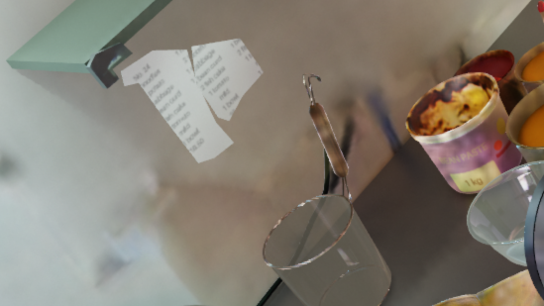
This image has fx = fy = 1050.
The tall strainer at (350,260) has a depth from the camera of 1.52 m.
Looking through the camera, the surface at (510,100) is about 1.75 m away.
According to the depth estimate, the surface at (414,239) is 1.66 m from the camera.
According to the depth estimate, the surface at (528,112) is 1.62 m from the camera.
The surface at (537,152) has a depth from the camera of 1.51 m.
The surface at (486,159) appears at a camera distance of 1.62 m.
